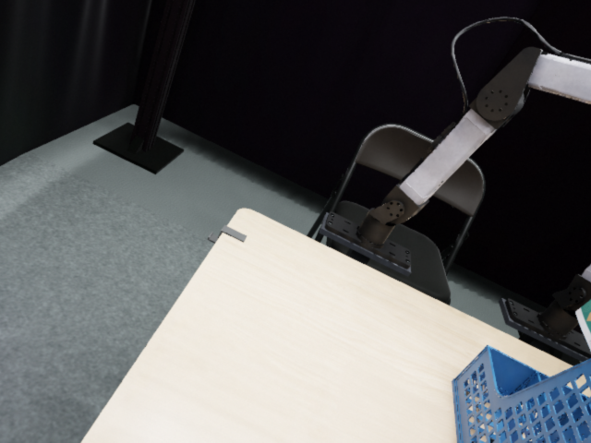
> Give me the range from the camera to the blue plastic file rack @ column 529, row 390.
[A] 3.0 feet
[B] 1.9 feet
B
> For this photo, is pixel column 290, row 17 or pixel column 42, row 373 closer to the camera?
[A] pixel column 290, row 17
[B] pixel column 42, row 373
B
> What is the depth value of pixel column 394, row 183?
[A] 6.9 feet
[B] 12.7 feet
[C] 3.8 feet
A
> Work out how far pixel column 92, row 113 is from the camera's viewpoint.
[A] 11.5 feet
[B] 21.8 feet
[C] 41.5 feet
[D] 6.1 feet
D
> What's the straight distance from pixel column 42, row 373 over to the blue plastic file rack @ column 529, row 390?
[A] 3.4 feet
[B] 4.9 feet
A
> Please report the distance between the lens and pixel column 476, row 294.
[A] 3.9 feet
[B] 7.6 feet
B
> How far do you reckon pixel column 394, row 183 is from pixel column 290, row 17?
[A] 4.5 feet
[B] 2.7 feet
B
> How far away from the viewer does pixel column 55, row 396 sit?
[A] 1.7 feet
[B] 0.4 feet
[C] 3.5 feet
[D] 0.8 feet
C
